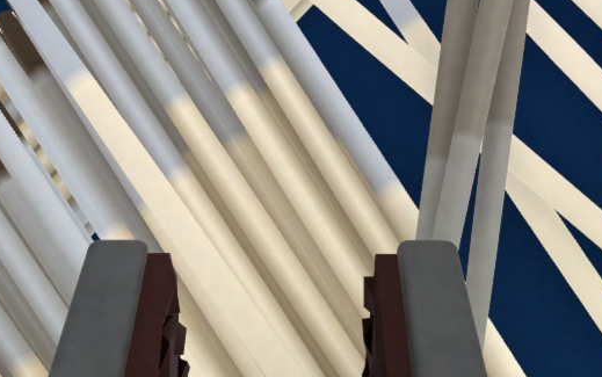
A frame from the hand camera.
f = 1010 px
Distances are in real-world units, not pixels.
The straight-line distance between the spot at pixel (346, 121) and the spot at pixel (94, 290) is 75 mm.
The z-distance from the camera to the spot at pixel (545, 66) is 185 mm.
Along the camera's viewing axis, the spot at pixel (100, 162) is 159 mm out.
